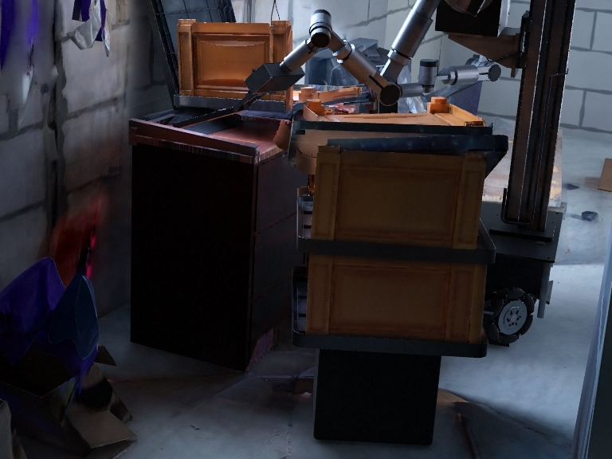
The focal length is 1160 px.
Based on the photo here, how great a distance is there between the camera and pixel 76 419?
8.879 feet

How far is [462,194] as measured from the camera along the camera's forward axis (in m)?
2.606

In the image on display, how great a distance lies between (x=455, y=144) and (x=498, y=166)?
2.038 metres

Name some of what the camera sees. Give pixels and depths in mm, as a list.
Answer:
- blue plastic bag [77,308]: 2663 mm

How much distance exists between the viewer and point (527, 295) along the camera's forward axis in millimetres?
3490

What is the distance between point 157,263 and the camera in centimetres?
328.1

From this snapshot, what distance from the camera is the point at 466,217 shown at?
8.622 feet

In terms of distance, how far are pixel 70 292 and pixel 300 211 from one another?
0.613 meters

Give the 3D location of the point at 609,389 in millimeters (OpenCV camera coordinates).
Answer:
(528, 278, 2015)

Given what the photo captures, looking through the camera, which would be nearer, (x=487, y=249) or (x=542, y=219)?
(x=487, y=249)

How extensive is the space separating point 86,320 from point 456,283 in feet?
2.811

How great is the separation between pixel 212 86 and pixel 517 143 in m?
0.910

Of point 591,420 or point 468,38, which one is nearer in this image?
point 591,420

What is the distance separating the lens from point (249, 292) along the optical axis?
3.184 m

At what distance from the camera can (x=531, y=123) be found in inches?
134.36

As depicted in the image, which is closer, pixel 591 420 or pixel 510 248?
pixel 591 420

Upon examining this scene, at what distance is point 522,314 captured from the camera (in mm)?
3499

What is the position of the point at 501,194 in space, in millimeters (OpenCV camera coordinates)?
(713, -129, 4219)
